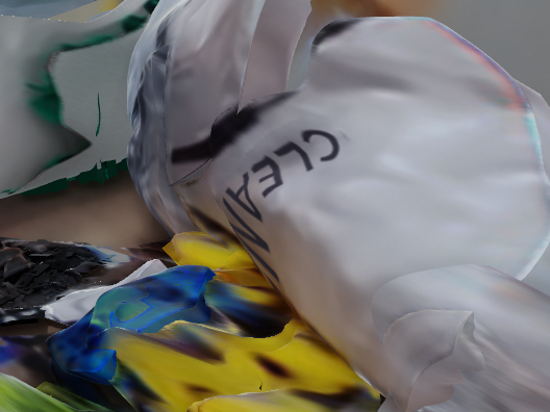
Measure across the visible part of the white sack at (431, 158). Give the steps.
Real size ≈ 18.7 cm
Edges: (292, 310), (509, 74)
Size in pixels = √((509 − 292)² + (310 − 74)²) = 321 px
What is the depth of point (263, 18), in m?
0.297
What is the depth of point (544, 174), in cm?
24.7
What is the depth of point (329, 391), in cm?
25.5
